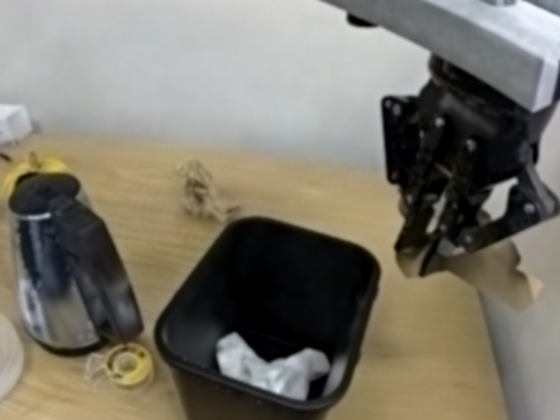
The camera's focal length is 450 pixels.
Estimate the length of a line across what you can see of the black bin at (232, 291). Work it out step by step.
Real size ≈ 15.2 cm
Edges: (169, 300), (354, 374)
Size in the image = √((354 − 169)² + (374 − 300)²) = 199 px
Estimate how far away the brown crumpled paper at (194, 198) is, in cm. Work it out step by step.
Real size ≈ 5.8 cm
Edges: (185, 208), (212, 182)
Size in the image = √((212 − 185)² + (208 − 182)²) = 37 px
Distance = focal length × real size ÷ size in the image = 450 × 5.8 ÷ 37 = 70.5 cm
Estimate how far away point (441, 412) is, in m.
0.48
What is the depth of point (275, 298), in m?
0.49
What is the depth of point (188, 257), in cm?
60.5
